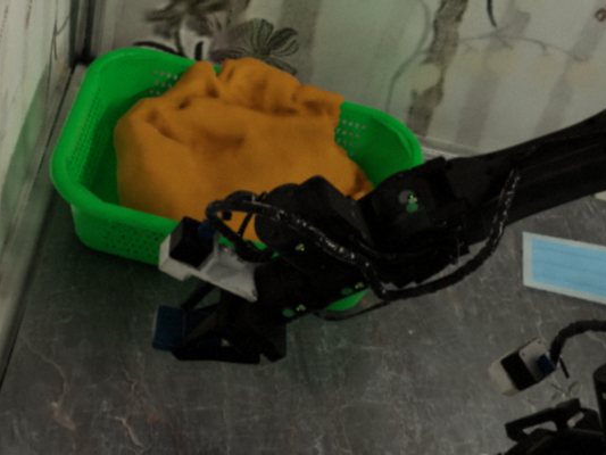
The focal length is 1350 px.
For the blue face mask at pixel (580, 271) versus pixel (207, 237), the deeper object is the blue face mask at pixel (580, 271).
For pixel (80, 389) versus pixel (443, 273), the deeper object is pixel (443, 273).
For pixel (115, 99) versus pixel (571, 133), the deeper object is pixel (115, 99).
